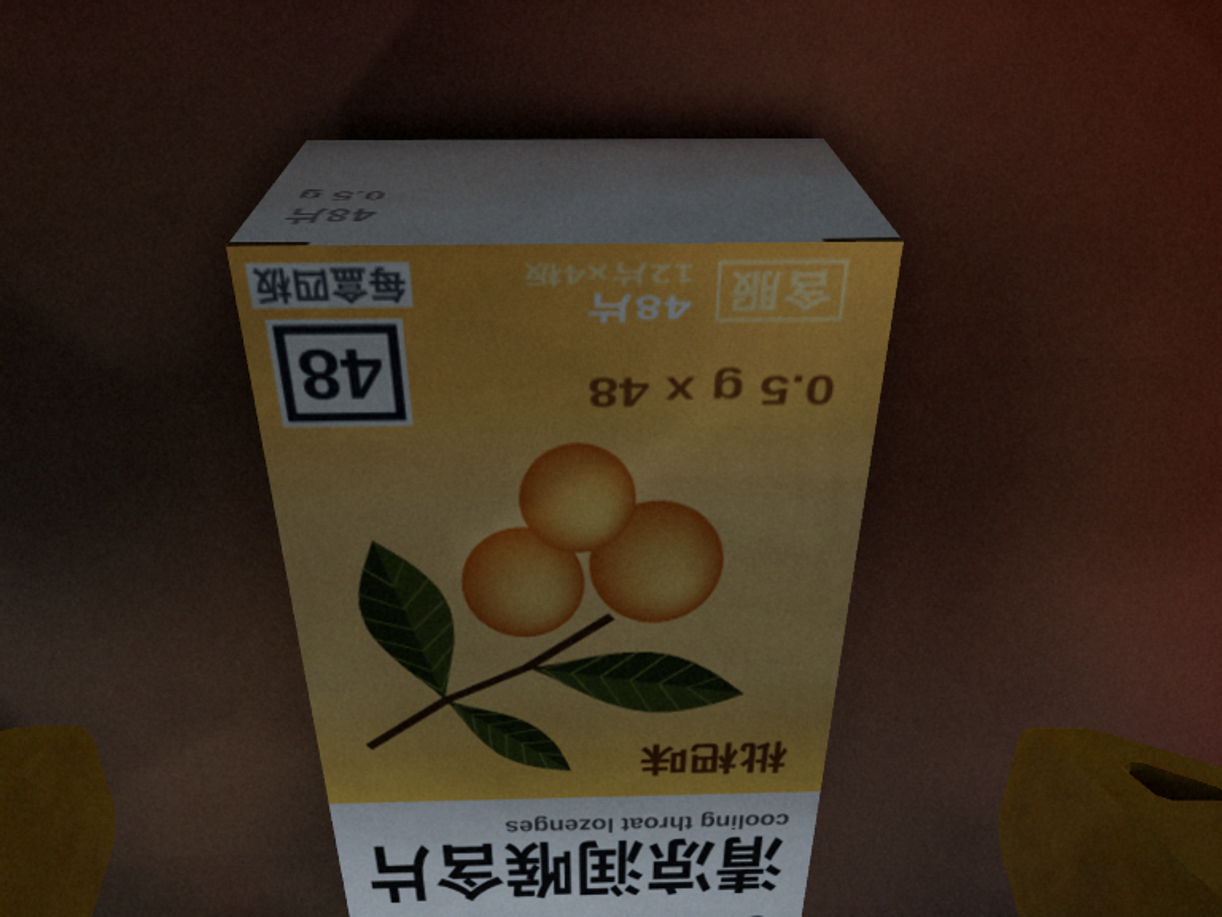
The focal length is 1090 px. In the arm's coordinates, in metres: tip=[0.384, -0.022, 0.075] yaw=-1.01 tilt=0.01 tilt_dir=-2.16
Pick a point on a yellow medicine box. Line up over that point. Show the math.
Yellow medicine box: at (603, 336)
Going straight down, the gripper lands at: (554, 687)
Error right in the picture ≈ 0.005 m
Error up in the picture ≈ 0.037 m
Picture right, in the arm's axes = (cos(yaw), sin(yaw)) = (cos(-1.01), sin(-1.01)) = (0.532, -0.847)
Picture up, in the arm's axes = (-sin(yaw), cos(yaw)) = (0.847, 0.532)
Move = error right × picture right + error up × picture up = 0.005 × (0.532, -0.847) + 0.037 × (0.847, 0.532) = (0.034, 0.015) m
New position = tip + move = (0.384, -0.022) + (0.034, 0.015) = (0.418, -0.007) m
Length of the move = √(0.034² + 0.015²) = 0.037 m
Lined up to begin with (within 0.02 m)? 0.037 ≥ 0.02, so no
